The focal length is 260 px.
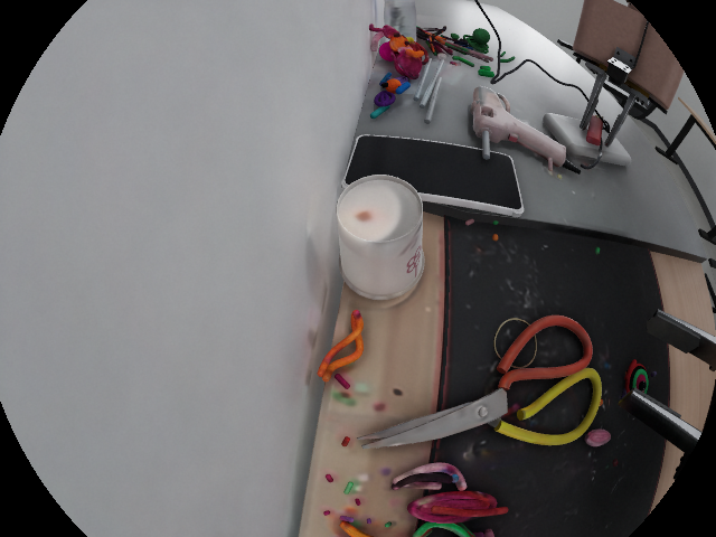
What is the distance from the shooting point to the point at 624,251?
186 millimetres

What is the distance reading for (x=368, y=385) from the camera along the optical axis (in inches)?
6.82

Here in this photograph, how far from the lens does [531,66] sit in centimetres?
35.8

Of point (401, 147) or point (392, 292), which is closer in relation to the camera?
point (392, 292)

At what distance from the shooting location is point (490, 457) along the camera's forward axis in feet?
0.447

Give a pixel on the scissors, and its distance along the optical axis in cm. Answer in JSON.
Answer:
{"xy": [492, 406], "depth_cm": 14.5}

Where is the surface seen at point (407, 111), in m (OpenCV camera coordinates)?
(0.061, -0.191, 0.277)

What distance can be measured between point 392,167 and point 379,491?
0.262 m

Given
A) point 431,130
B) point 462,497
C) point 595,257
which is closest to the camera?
point 462,497

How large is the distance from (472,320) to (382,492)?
5.68 inches

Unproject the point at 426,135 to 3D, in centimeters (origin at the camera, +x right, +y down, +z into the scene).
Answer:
(7.4, -14.3, 25.3)

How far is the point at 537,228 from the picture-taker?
8.18 inches

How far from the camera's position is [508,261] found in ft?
0.650

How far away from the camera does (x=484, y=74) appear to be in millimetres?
316

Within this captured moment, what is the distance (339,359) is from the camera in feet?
0.582

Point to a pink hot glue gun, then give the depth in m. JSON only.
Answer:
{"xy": [500, 119], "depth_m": 0.221}

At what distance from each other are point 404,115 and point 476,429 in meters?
0.320

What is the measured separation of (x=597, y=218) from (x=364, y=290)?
25.9 centimetres

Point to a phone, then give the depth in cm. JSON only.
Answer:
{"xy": [471, 179], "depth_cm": 21.0}

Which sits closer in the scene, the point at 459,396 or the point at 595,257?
the point at 459,396

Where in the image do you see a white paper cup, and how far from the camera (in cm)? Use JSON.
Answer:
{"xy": [388, 207], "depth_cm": 15.3}
